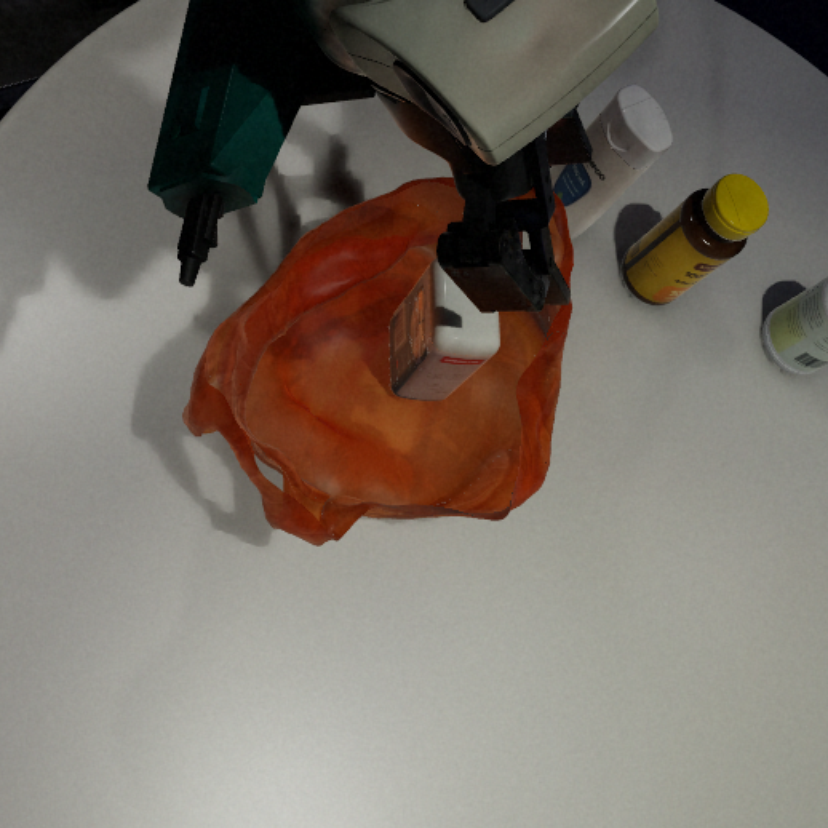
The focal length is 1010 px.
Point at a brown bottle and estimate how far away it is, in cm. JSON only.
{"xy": [643, 264], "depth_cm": 70.4}
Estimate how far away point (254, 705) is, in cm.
58.1
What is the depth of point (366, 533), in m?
0.63
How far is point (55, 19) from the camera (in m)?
0.78
